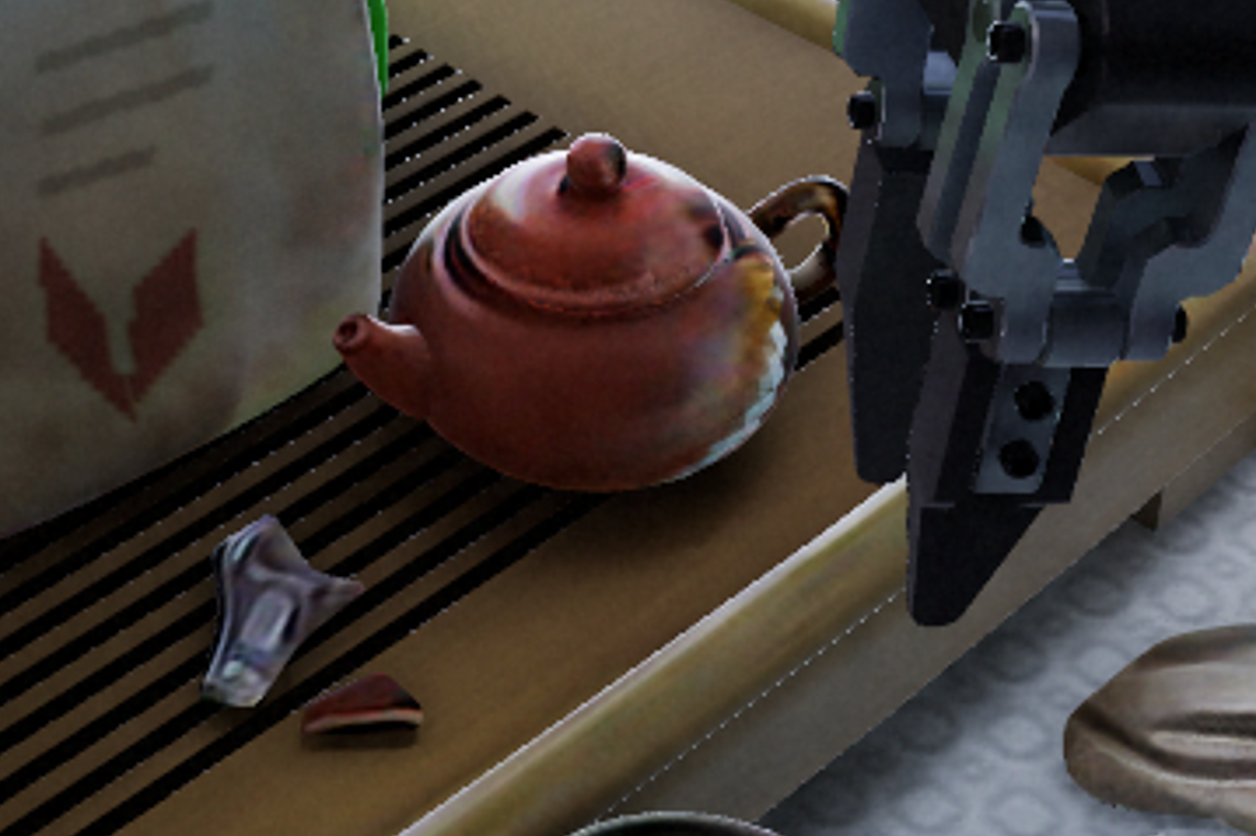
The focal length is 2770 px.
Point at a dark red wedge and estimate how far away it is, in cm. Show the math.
Pixel: (351, 708)
Edge pixels: (307, 703), (418, 703)
Apparent size = 418 - 307 = 111 px
Physical size: about 2.1 cm
Depth = focal length * physical size / apparent size = 2770 * 2.1 / 111 = 52.4 cm
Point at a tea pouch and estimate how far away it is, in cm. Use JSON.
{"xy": [162, 232], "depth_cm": 56.3}
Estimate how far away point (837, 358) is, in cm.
62.6
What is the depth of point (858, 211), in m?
0.416
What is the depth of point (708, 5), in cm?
75.3
